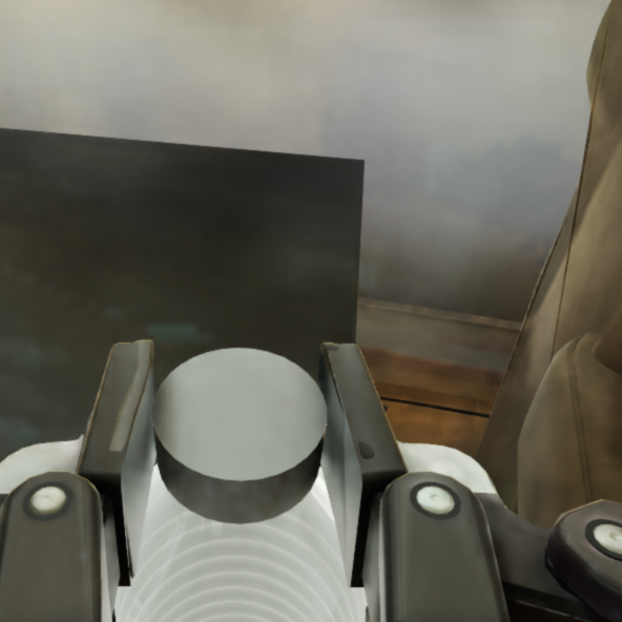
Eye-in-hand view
### Can you tell me whether the surface at (537, 522) or the surface at (52, 181) is closer to the camera?
a: the surface at (52, 181)
b: the surface at (537, 522)
b: the surface at (537, 522)

### Of the two, the surface at (346, 430) and the surface at (522, 261), which is closest to the camera?
a: the surface at (346, 430)
b: the surface at (522, 261)
a: the surface at (346, 430)

### Depth estimate for the surface at (207, 505), please.
a: 221 mm
b: 465 mm
c: 50 mm
d: 106 mm
d: 106 mm

### how far is it the surface at (346, 430) to the surface at (522, 261)
a: 1618 mm
b: 851 mm
b: 851 mm

### does the camera sit more than 60 mm from the surface at (14, 498)
a: No
b: Yes
b: Yes

### What's the spatial distance between the surface at (207, 505) and the surface at (14, 498)?
a: 37 mm
b: 13 mm
c: 22 mm
a: 37 mm

